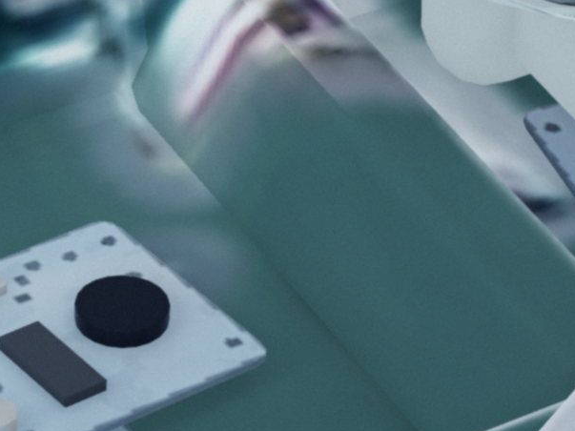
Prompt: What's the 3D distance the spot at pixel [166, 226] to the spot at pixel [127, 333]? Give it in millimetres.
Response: 28

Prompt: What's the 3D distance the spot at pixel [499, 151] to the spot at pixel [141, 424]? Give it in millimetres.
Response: 72

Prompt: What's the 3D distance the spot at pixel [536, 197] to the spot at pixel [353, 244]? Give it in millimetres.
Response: 37

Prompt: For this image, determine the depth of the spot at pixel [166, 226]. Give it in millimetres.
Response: 485

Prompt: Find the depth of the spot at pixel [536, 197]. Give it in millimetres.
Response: 497

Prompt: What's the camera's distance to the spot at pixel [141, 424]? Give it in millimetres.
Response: 458

